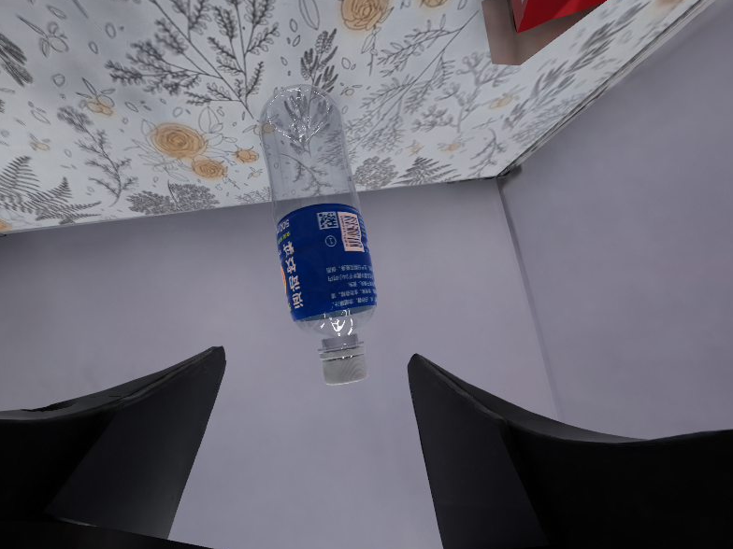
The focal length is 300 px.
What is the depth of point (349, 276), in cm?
18.5
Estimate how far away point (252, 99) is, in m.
0.21
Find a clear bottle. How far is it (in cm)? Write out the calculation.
Location: (291, 131)
Opposite edges: (292, 85), (343, 358)
Span in pixels = sqrt((343 - 292)**2 + (358 - 85)**2) = 278 px
True span ~ 18.2 cm
Distance from the camera = focal length * true span / span in pixels = 300 * 18.2 / 278 = 19.6 cm
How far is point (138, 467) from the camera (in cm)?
8.5
